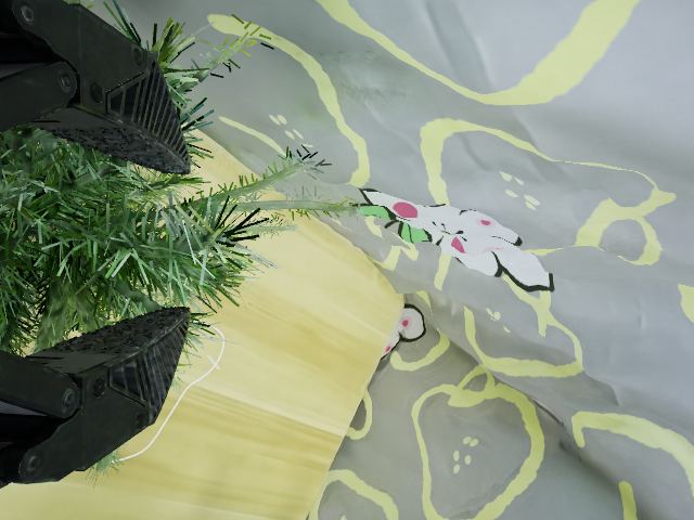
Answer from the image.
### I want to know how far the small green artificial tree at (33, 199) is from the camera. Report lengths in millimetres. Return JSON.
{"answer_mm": 210}

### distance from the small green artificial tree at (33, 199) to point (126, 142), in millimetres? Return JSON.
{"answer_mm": 85}

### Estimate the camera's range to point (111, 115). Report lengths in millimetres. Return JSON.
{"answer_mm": 129}

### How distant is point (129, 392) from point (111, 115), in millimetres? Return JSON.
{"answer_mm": 77}

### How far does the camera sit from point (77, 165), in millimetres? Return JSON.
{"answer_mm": 205}

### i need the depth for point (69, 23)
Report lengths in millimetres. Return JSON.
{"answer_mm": 113}

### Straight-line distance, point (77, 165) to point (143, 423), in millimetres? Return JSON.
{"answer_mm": 117}

